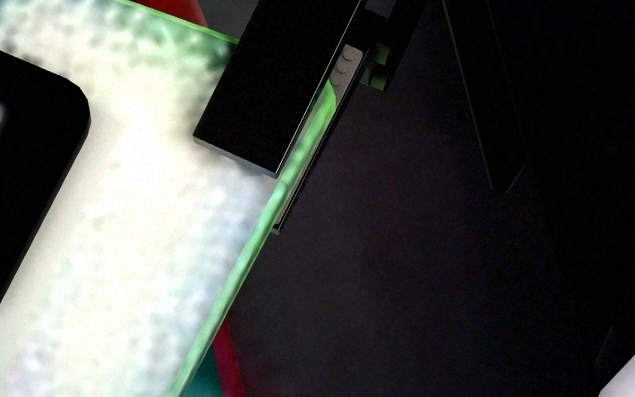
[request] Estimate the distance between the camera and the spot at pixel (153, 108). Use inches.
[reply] 25.7
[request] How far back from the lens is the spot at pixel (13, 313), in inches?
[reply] 25.0
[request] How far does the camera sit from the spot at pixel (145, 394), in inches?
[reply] 24.7
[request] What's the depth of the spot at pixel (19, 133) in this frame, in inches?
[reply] 25.2
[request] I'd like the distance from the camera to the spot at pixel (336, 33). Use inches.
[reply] 25.2
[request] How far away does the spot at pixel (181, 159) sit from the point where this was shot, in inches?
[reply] 25.5
